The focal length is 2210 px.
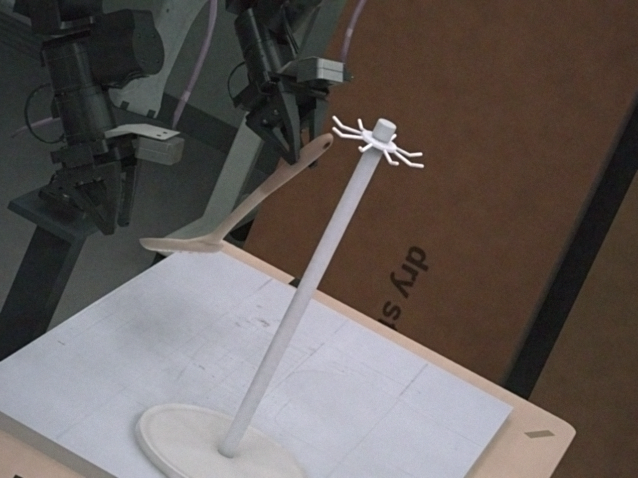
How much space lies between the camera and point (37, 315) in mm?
3046

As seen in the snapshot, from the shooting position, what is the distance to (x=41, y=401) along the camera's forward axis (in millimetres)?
2454

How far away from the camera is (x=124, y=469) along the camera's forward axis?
238.8 centimetres

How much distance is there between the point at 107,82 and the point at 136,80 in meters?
0.600

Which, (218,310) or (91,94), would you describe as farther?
(218,310)

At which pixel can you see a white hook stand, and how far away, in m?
(225, 454), 2.488 m

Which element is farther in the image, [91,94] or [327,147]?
[327,147]

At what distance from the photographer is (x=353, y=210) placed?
7.865 ft

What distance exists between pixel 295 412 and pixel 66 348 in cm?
30.4

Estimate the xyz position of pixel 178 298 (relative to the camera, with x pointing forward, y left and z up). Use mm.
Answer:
(2899, 184, -79)

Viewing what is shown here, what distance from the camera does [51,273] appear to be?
9.931 ft

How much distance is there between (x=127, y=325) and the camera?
2.749 meters

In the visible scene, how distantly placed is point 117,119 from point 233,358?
37.2cm

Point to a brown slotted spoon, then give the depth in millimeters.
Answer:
[215, 240], 2633 millimeters

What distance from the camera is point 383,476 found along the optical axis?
8.723 feet

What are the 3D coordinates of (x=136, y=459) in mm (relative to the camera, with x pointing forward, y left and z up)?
(2422, 199, -241)

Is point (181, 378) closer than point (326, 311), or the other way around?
point (181, 378)

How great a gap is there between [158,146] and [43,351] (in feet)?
1.259

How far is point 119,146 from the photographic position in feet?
7.654
